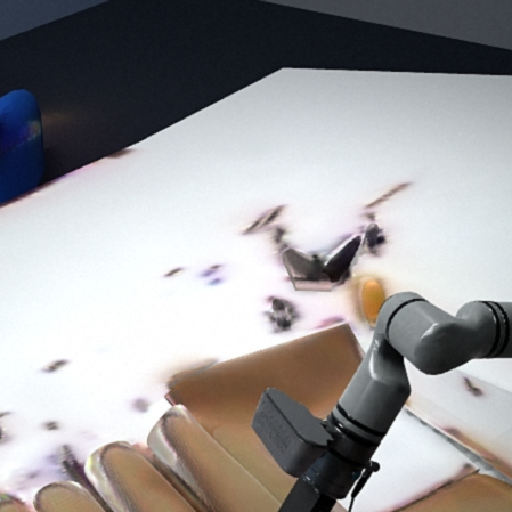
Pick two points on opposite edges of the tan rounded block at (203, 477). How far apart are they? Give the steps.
True size ≈ 7.6 cm
Edge pixels: (188, 492), (229, 455)
Apparent size = sqrt((229 - 188)^2 + (492 - 455)^2) = 55 px
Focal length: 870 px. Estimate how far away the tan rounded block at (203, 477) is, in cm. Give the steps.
Depth = focal length * true size / apparent size = 870 * 7.6 / 55 = 120.2 cm
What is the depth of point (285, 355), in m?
1.438
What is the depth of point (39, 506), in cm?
113.2
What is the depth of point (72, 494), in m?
1.135
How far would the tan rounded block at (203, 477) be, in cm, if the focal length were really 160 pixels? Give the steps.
Depth = focal length * true size / apparent size = 160 * 7.6 / 55 = 22.1 cm
